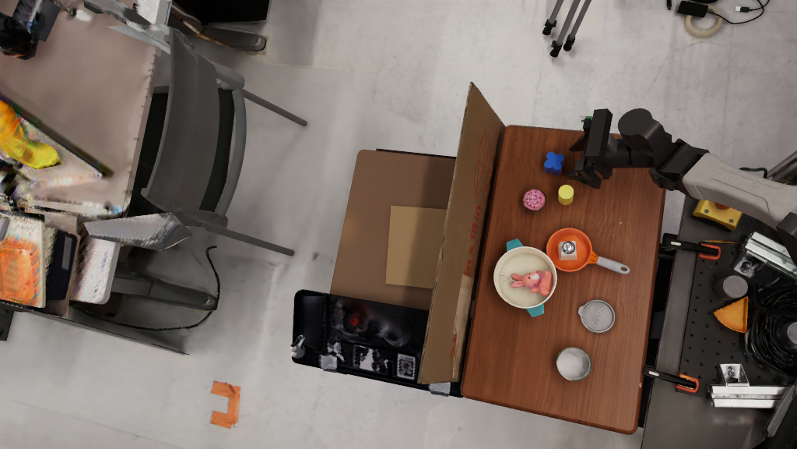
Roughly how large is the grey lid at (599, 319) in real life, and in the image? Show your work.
Real size ≈ 6.6 cm
Opposite edges: (590, 300), (605, 331)
Apparent size = √((605 - 590)² + (331 - 300)²) = 34 px
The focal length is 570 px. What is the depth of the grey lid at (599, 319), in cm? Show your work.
Distance from the camera = focal length · real size / apparent size = 570 · 6.6 / 34 = 110.6 cm
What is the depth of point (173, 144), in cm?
152.1
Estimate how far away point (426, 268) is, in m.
1.401
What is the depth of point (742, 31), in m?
1.916
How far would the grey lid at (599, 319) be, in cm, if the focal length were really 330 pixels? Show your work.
Distance from the camera = focal length · real size / apparent size = 330 · 6.6 / 34 = 64.1 cm
